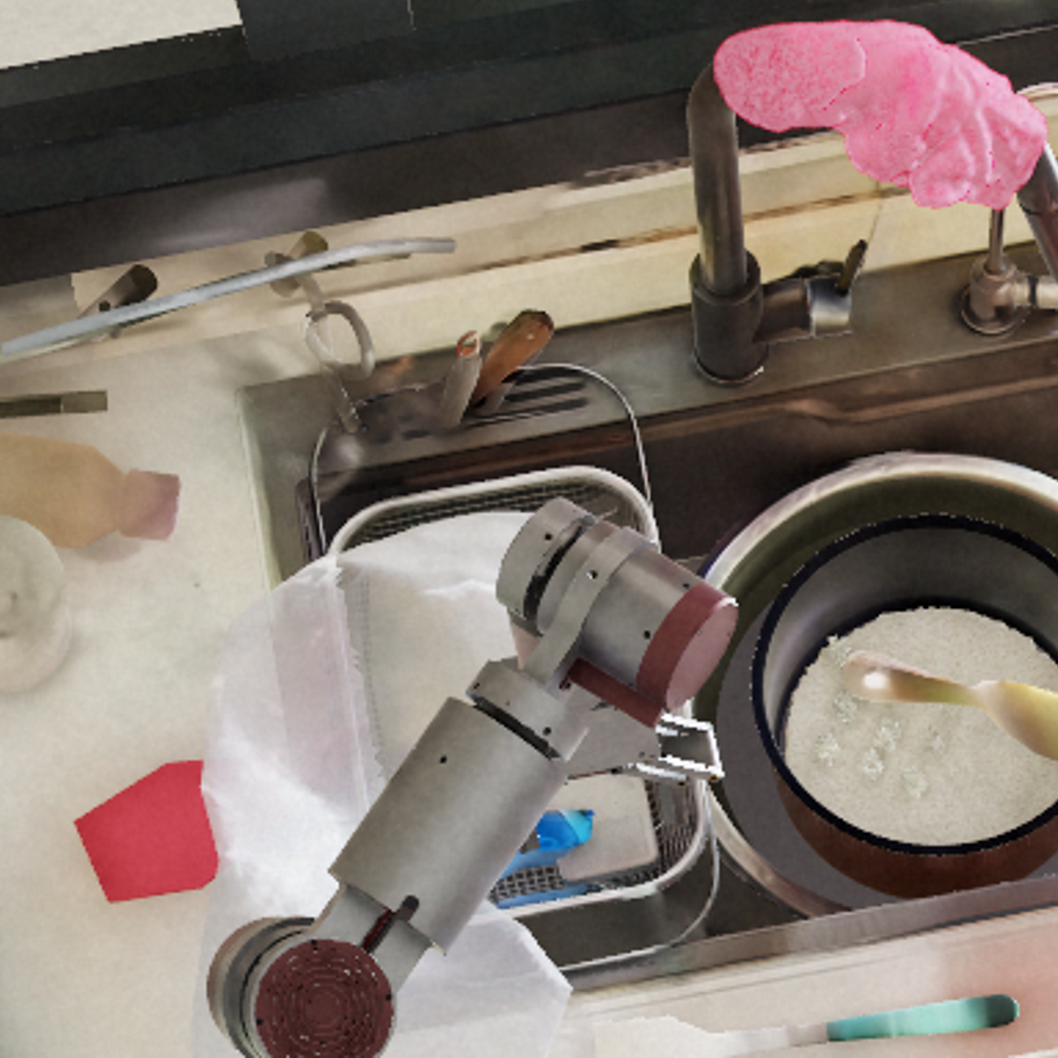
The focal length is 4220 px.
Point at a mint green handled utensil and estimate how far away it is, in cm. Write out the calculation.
Position in the image: (659, 1042)
Opposite edges: (595, 1043), (1018, 1015)
Size in the image = √((1018 - 595)² + (1043 - 1015)²) = 424 px
Physical size ≈ 25.4 cm
Distance from the camera = focal length × physical size / size in the image = 4220 × 25.4 / 424 = 252.8 cm
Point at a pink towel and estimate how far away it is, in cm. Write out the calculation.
Position in the image: (899, 114)
Opposite edges: (745, 30), (1032, 171)
Size in the image = √((1032 - 745)² + (171 - 30)²) = 320 px
Physical size ≈ 18.2 cm
Distance from the camera = focal length × physical size / size in the image = 4220 × 18.2 / 320 = 240.0 cm
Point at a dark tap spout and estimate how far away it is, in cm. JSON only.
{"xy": [720, 241], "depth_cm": 258.6}
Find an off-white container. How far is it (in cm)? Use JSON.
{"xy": [6, 604], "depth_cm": 261.0}
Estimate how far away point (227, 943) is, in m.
2.18
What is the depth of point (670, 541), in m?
2.89
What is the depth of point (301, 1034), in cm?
206.1
